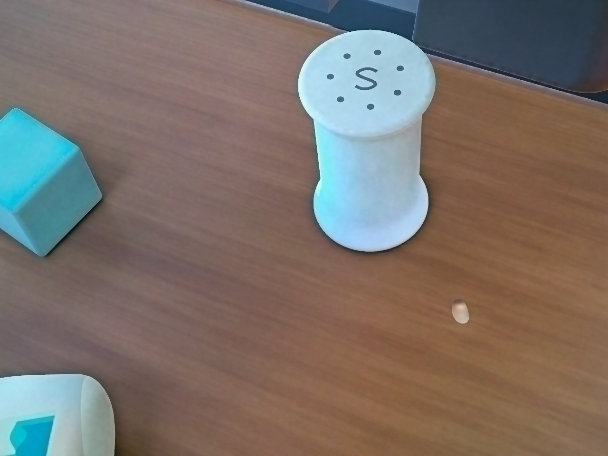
| depth to the white spool shaped shaker located at (x=363, y=126) | 19.3 cm. |
| point-to-point distance the spot at pixel (x=345, y=378)–the spot at pixel (x=407, y=350) | 1.6 cm. |
| the white spool shaped shaker located at (x=363, y=126) to the blue cube located at (x=53, y=195) straight line | 8.4 cm. |
| the spot at pixel (x=329, y=167) distance from lens | 21.3 cm. |
| the spot at pixel (x=77, y=25) distance from lens | 28.3 cm. |
| distance from camera to the blue cube located at (x=53, y=195) | 23.0 cm. |
| dist the spot at pixel (x=407, y=286) to the spot at pixel (x=237, y=205) | 5.0 cm. |
| the spot at pixel (x=407, y=350) observed depth | 21.9 cm. |
